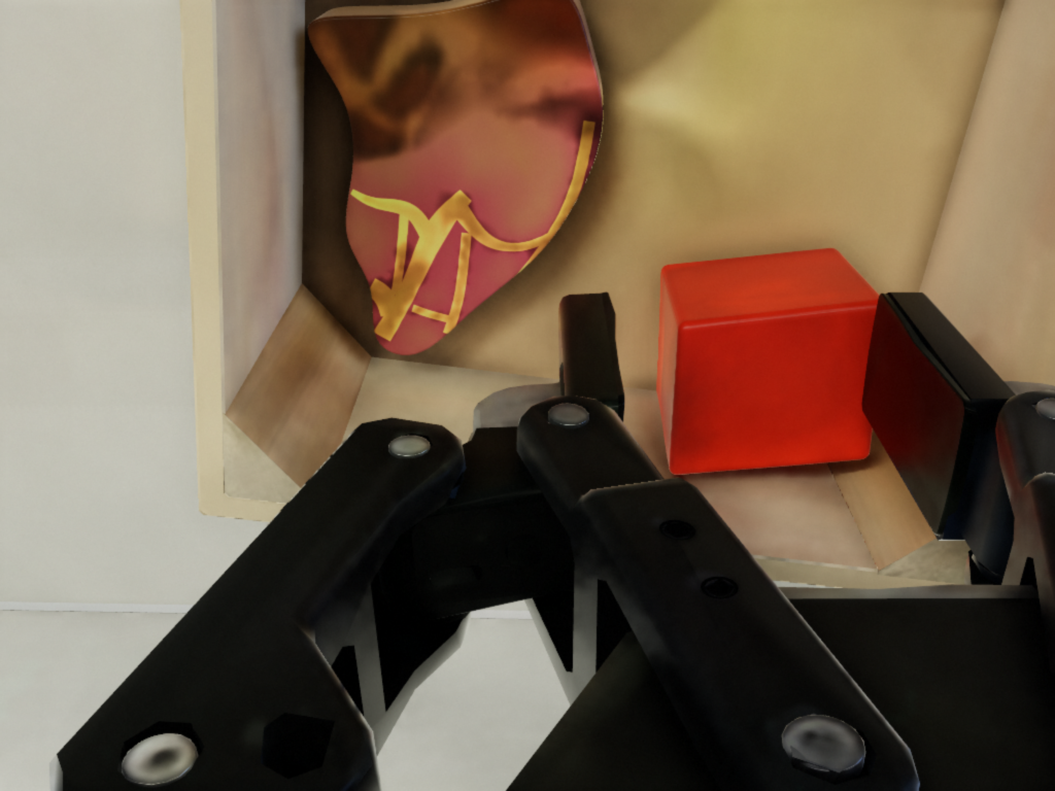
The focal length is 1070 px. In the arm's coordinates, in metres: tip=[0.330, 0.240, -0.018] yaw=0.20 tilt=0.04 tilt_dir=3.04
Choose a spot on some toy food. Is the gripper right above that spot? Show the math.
Toy food: at (501, 98)
Spot straight below the gripper: (728, 331)
Offset right in the image ≈ -0.038 m
Offset up in the image ≈ 0.033 m
Image right, in the arm's axes = (cos(yaw), sin(yaw)) = (cos(0.20), sin(0.20)) = (0.980, 0.199)
Image up, in the arm's axes = (-sin(yaw), cos(yaw)) = (-0.199, 0.980)
Move = offset right × image right + offset up × image up = -0.038 × (0.980, 0.199) + 0.033 × (-0.199, 0.980) = (-0.044, 0.025) m
Target = tip + move = (0.330, 0.240) + (-0.044, 0.025) = (0.286, 0.265) m
Distance to move = √((-0.044)² + 0.025²) = 0.051 m
Lined up (within 0.02 m)? 0.051 ≥ 0.02, so no
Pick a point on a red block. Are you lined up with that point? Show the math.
Red block: at (802, 377)
Spot straight below the gripper: (728, 331)
Offset right in the image ≈ 0.014 m
Offset up in the image ≈ -0.008 m
Image right, in the arm's axes = (cos(yaw), sin(yaw)) = (cos(0.20), sin(0.20)) = (0.980, 0.199)
Image up, in the arm's axes = (-sin(yaw), cos(yaw)) = (-0.199, 0.980)
Move = offset right × image right + offset up × image up = 0.014 × (0.980, 0.199) + (-0.008) × (-0.199, 0.980) = (0.015, -0.005) m
Target = tip + move = (0.330, 0.240) + (0.015, -0.005) = (0.345, 0.235) m
Distance to move = √(0.015² + (-0.005)²) = 0.016 m
Lined up (within 0.02 m)? 0.016 < 0.02, so yes
